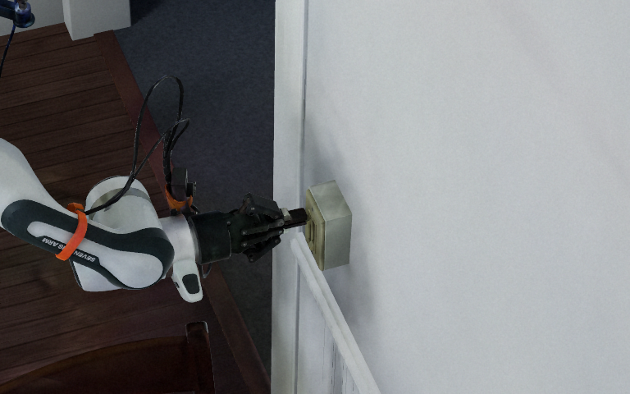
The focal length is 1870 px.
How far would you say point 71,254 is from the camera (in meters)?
2.56

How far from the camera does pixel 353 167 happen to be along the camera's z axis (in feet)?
8.90

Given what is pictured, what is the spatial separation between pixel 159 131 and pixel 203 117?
11.6 centimetres

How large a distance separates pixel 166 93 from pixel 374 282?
200.9cm

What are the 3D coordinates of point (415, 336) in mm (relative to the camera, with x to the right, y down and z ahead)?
(140, 194, 2613)

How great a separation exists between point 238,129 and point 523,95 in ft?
8.52

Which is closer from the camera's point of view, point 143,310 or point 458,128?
point 458,128

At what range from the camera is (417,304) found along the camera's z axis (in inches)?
101.09

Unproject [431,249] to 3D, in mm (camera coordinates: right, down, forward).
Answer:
(153, 69, 2452)

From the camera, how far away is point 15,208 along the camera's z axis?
2509 mm

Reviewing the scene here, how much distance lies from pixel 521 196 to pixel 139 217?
0.71 m

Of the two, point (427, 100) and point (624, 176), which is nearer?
point (624, 176)

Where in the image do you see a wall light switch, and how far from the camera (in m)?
[333,234], 2.792 m

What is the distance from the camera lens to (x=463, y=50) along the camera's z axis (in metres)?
2.17

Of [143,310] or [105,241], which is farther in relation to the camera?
[143,310]

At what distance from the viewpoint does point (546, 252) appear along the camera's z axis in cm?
206.6

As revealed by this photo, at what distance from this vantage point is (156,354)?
114.36 inches

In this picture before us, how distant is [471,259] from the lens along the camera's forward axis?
2.31 metres
